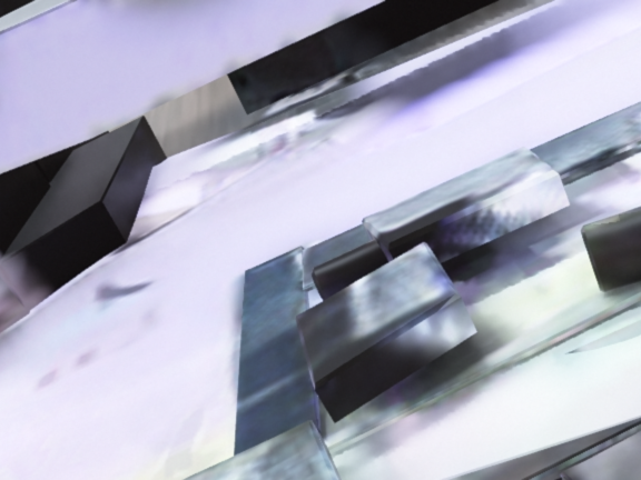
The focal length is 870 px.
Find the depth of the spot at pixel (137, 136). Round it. 16 inches
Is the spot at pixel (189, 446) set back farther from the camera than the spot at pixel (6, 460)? no
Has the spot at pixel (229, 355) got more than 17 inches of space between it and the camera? no
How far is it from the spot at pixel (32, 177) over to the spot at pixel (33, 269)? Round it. 3 inches
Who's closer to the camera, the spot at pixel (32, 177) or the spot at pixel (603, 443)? the spot at pixel (603, 443)
